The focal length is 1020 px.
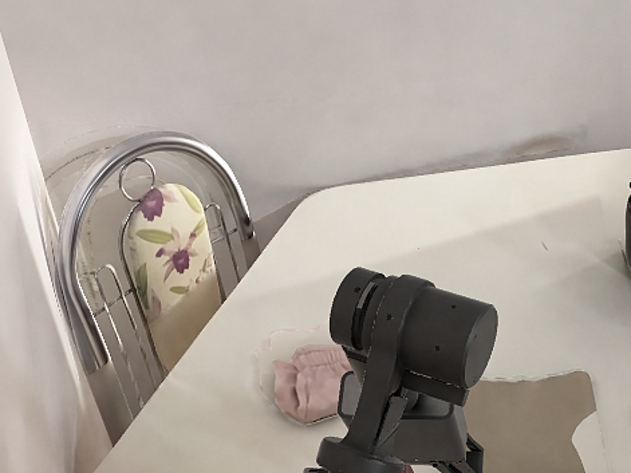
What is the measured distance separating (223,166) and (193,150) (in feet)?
0.204

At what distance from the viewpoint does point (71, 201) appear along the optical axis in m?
1.421

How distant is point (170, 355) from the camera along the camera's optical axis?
61.99 inches

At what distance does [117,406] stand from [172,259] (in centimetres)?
23.7

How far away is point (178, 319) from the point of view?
157.0cm

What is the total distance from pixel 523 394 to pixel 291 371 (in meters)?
0.292

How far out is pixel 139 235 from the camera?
149.1 cm

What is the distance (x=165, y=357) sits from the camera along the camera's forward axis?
5.156 ft

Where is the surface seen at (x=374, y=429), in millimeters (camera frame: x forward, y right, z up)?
(684, 40, -130)

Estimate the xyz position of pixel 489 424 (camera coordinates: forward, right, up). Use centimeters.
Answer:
(122.7, 21.1, -22.7)

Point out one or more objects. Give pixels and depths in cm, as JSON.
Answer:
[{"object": "chair", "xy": [165, 279], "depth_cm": 153.8}]

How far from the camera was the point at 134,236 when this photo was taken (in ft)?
4.888

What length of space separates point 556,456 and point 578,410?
0.272 feet

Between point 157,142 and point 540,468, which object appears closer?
point 540,468

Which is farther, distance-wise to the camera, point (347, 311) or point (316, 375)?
point (316, 375)

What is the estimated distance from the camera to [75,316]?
1449mm

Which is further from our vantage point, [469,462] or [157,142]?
[157,142]

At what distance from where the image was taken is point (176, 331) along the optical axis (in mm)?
1571
